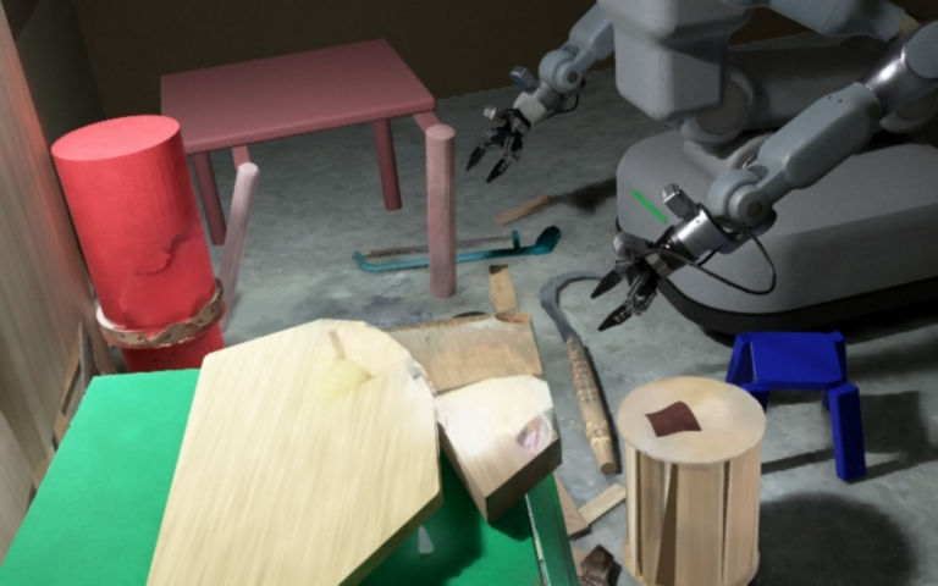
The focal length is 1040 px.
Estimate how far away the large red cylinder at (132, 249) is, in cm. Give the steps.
Physical size ≈ 19.4 cm
Opposite edges: (86, 262), (203, 230)
Apparent size = √((203 - 86)² + (262 - 230)²) = 121 px
Depth = focal length × physical size / apparent size = 1040 × 19.4 / 121 = 166.7 cm
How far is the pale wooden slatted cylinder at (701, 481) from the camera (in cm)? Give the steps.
Physical size ≈ 18.4 cm
Opposite edges: (625, 481), (760, 481)
Apparent size = 760 - 625 = 135 px
Depth = focal length × physical size / apparent size = 1040 × 18.4 / 135 = 141.7 cm
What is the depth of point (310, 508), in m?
0.846
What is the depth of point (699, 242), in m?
1.602
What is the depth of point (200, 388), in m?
1.029
